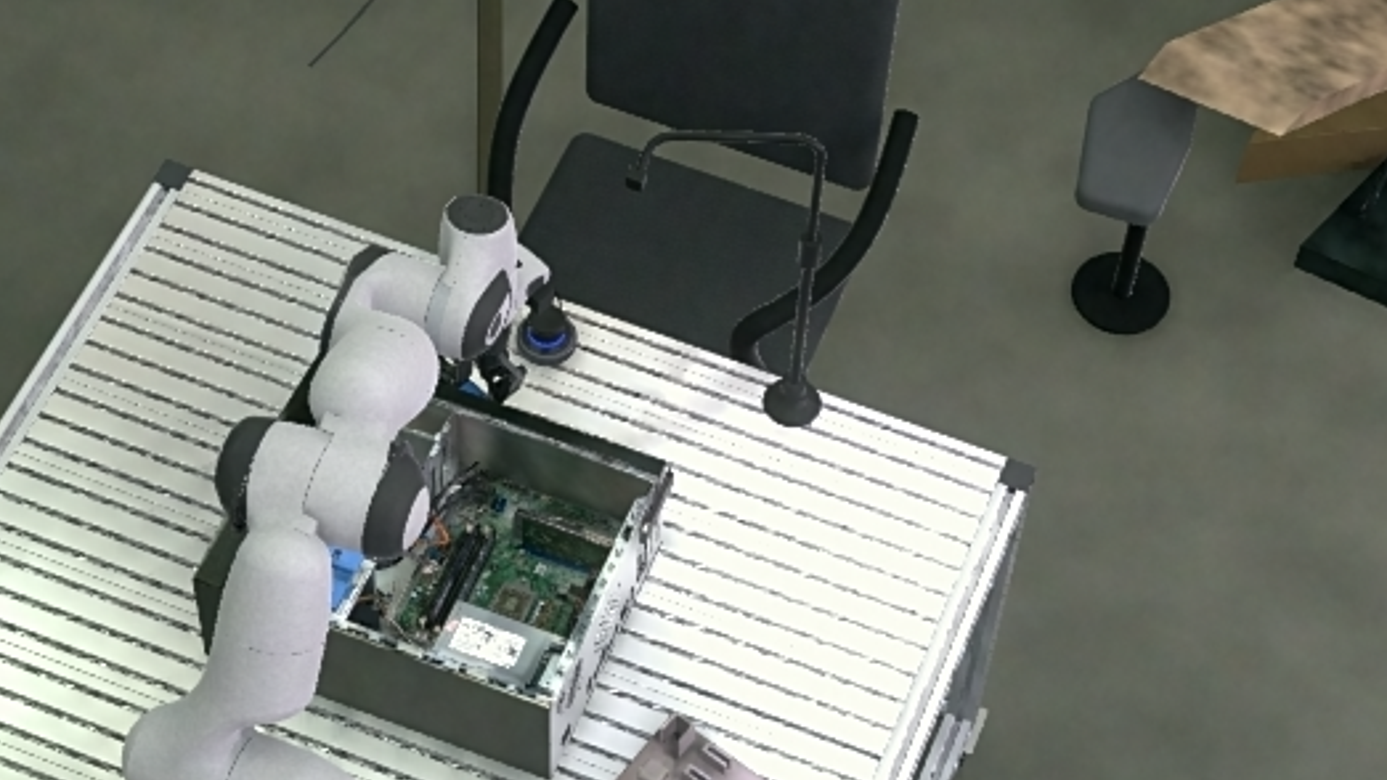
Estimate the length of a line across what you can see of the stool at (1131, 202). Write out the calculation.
Actual span ≈ 13.3 cm
Endpoints: (1074, 193), (1163, 207)
Span in pixels = sqrt((1163 - 1074)^2 + (207 - 193)^2) = 90 px
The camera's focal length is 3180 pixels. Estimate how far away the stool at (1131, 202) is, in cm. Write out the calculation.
Distance = focal length * actual span / span in pixels = 3180 * 13.3 / 90 = 469.9 cm
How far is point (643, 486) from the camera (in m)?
3.805
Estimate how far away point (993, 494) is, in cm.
396.1
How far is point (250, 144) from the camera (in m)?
5.143
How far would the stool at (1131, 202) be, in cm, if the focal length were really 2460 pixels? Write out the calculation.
Distance = focal length * actual span / span in pixels = 2460 * 13.3 / 90 = 363.5 cm
